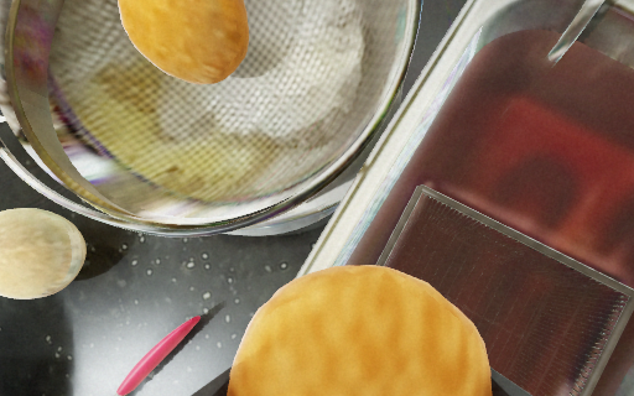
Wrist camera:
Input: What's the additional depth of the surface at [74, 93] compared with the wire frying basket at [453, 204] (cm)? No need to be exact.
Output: It's 10 cm deeper.
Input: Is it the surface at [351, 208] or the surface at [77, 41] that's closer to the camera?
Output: The surface at [351, 208] sits closer.
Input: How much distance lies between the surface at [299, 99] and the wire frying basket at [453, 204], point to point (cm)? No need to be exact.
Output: That's roughly 14 cm.
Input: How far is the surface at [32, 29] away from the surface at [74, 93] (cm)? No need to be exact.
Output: They're about 4 cm apart.
